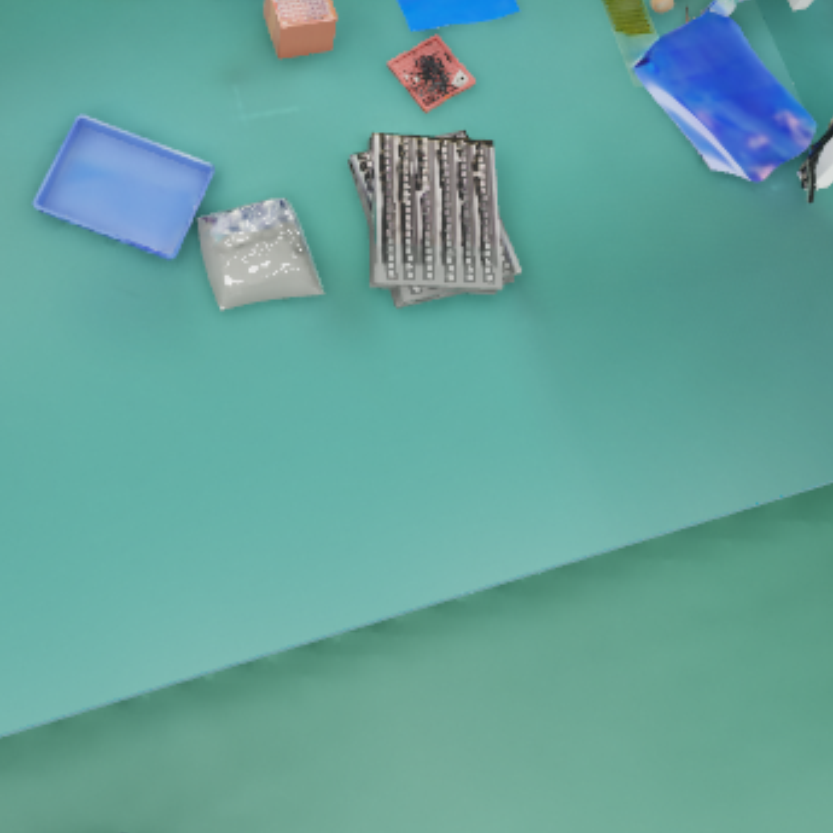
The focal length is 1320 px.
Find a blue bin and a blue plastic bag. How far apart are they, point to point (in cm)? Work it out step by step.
Blue bin: at (134, 204), depth ≈ 185.8 cm
Blue plastic bag: at (720, 68), depth ≈ 214.1 cm
Gap in the image plane ≈ 91.6 cm
Depth gap = 214.1 - 185.8 = 28.3 cm
Straight-line distance = √(gap in the image plane² + depth gap²) = √(91.6² + 28.3²) = 95.9 cm
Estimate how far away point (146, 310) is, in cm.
180.9
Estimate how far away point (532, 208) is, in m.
1.992
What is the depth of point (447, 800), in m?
2.385
